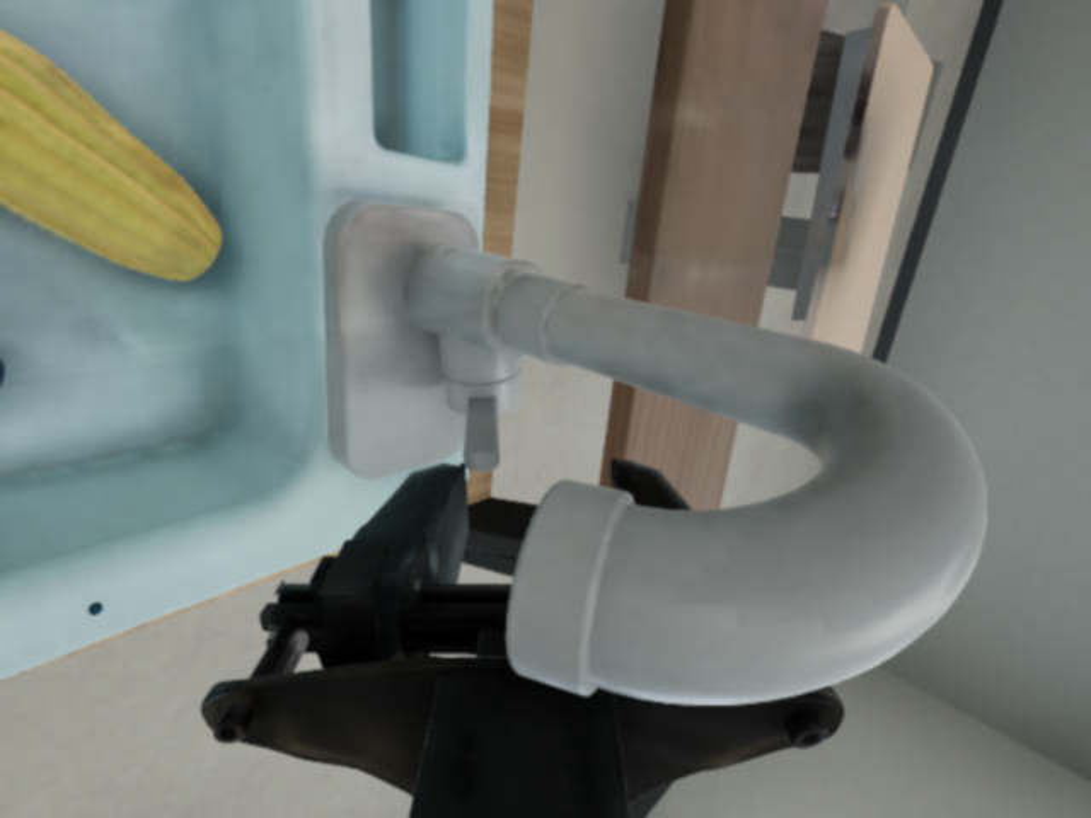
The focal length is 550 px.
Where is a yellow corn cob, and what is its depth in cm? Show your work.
Location: (166, 234)
Endpoints: (36, 224), (123, 127)
Size in the image = sqrt((123 - 36)^2 + (224 - 127)^2) = 130 px
Physical size ≈ 3.4 cm
Depth = focal length * physical size / size in the image = 550 * 3.4 / 130 = 14.4 cm
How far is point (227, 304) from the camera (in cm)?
19.4
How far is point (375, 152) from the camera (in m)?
0.164
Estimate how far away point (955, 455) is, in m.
0.069
